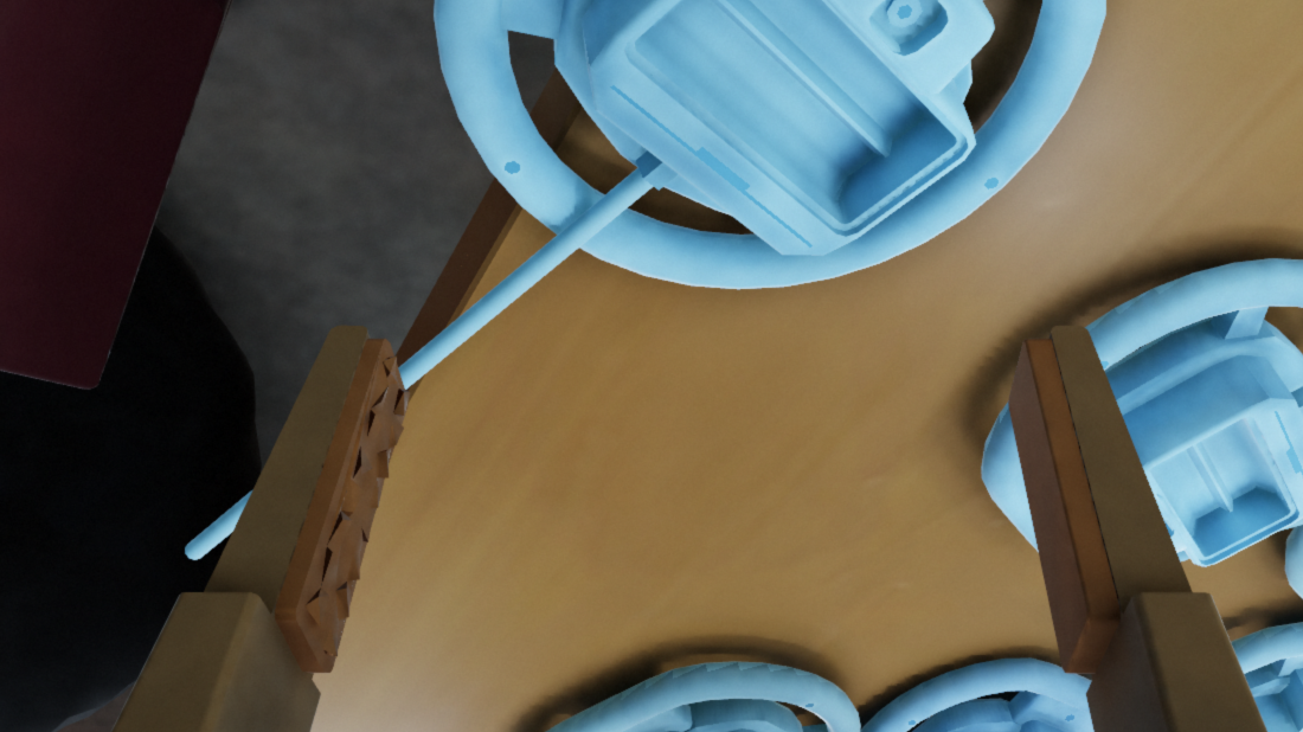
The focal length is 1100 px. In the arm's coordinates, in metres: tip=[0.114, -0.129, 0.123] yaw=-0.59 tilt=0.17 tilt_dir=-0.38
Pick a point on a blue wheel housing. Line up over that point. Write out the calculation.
Blue wheel housing: pixel (693, 27)
Spot straight below the gripper: (672, 148)
Gap right in the picture ≈ 0.006 m
Gap up in the picture ≈ 0.013 m
Picture right, in the arm's axes = (cos(yaw), sin(yaw)) = (cos(-0.59), sin(-0.59)) = (0.831, -0.556)
Picture up, in the arm's axes = (-sin(yaw), cos(yaw)) = (0.556, 0.831)
Move = gap right × picture right + gap up × picture up = 0.006 × (0.831, -0.556) + 0.013 × (0.556, 0.831) = (0.012, 0.007) m
New position = tip + move = (0.114, -0.129) + (0.012, 0.007) = (0.126, -0.122) m
Distance to move = √(0.012² + 0.007²) = 0.014 m
Already lined up (within 0.02 m)? 0.014 < 0.02, so yes
